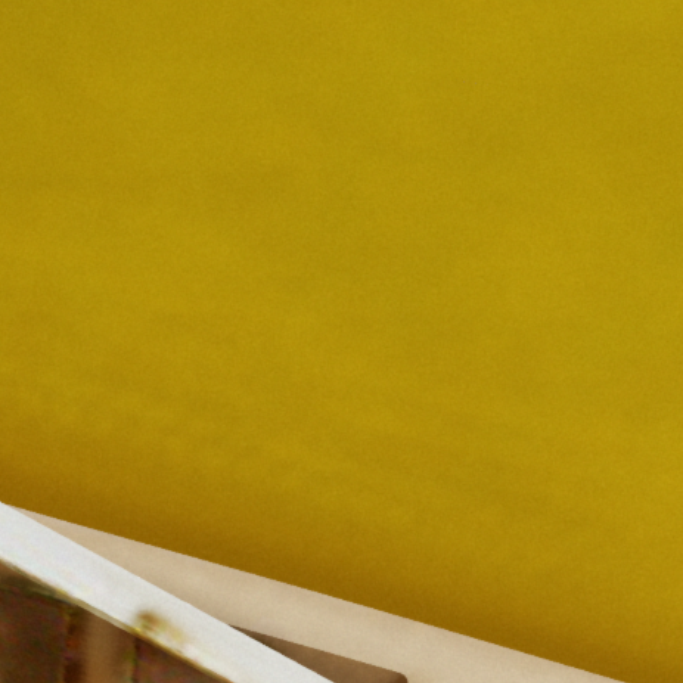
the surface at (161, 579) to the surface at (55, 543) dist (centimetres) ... 2.0
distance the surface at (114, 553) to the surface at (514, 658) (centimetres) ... 7.5
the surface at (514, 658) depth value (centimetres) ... 53.0
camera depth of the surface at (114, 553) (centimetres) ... 51.1
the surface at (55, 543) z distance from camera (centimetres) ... 50.4
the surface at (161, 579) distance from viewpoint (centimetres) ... 51.1
